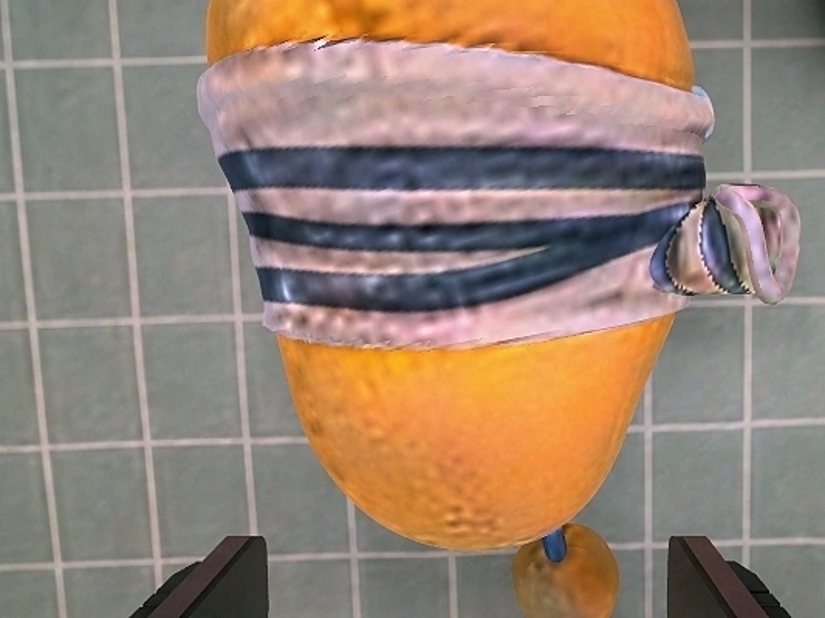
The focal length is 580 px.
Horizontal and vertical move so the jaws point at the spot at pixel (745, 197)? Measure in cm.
6.7 cm to the right, 8.3 cm up

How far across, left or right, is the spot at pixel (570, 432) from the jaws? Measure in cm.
2.3 cm to the right

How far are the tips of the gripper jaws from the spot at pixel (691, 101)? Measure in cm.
11.3 cm

